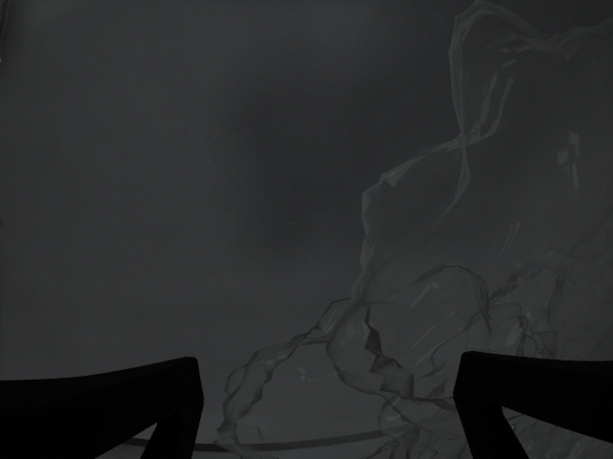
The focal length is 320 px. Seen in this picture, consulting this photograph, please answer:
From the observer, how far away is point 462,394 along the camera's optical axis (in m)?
0.064

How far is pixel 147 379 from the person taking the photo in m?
0.044

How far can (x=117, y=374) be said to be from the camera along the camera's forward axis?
0.041 m

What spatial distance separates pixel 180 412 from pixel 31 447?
0.131ft

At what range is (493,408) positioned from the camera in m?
0.054

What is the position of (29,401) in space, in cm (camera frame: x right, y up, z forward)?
(-3.0, -1.8, 2.1)

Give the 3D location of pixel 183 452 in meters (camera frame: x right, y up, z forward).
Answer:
(-0.026, -0.047, 0.052)

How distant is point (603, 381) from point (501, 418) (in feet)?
0.114

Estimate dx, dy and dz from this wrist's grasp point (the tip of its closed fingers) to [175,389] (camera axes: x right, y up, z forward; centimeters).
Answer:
(-3.2, 0.5, -1.6)

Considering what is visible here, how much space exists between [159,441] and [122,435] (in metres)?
0.021

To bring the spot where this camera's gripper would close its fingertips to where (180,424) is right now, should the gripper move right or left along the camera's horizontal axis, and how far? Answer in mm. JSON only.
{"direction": "left", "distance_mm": 33}

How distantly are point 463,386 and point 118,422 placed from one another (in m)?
0.073

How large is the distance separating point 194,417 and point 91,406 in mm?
39

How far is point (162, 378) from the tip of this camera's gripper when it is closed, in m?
0.039

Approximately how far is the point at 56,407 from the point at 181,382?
0.118 ft

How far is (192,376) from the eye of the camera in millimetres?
63

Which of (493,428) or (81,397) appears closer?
(81,397)

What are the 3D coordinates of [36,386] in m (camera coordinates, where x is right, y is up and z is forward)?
(-0.033, -0.020, 0.025)

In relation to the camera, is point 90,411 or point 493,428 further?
point 493,428

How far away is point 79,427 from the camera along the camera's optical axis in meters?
0.026

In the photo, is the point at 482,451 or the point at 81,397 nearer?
the point at 81,397

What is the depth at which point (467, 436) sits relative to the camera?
5.7 cm

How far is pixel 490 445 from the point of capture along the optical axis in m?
0.048

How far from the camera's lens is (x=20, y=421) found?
0.057 ft
